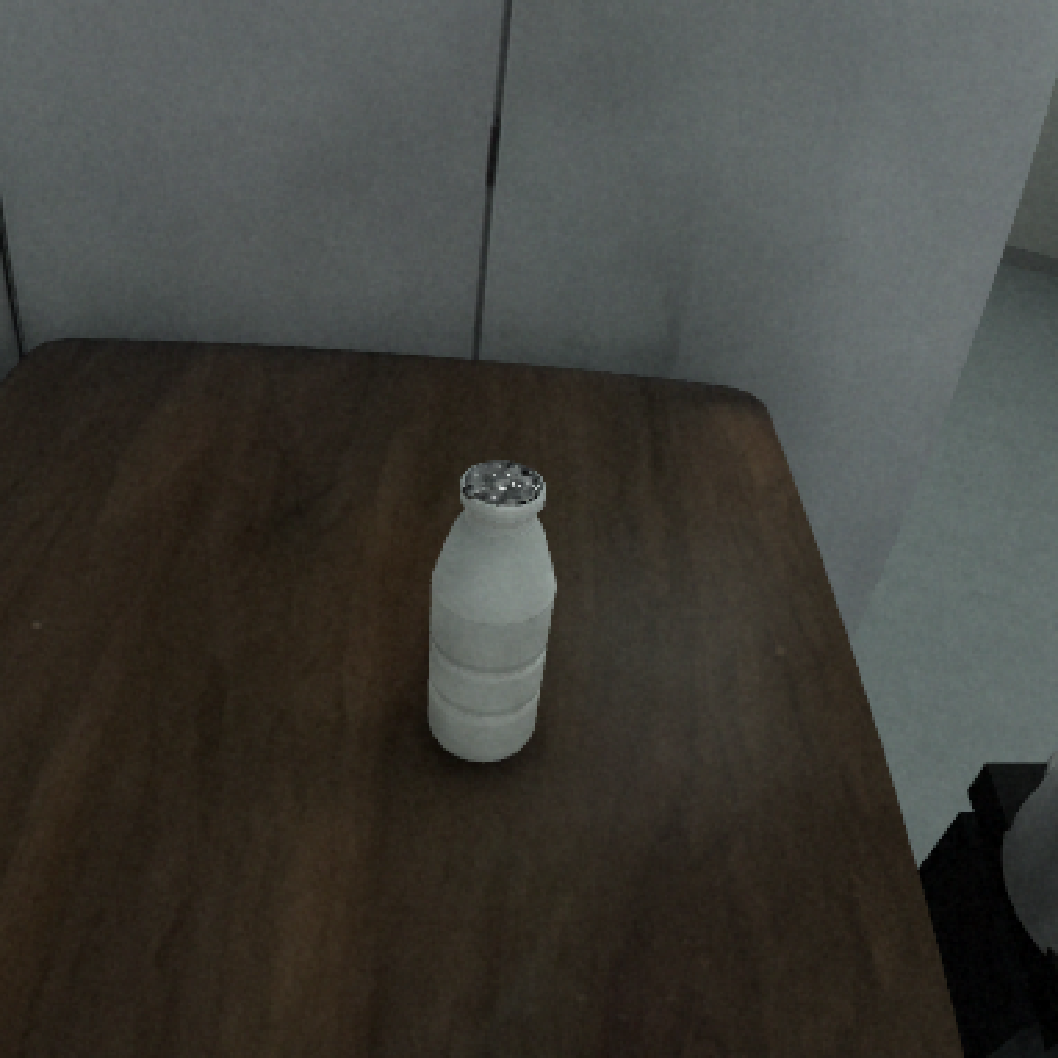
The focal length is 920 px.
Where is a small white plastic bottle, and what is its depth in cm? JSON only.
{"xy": [499, 516], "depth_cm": 32.5}
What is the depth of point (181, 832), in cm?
35.8
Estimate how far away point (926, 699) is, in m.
1.52
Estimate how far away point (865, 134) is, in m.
0.58
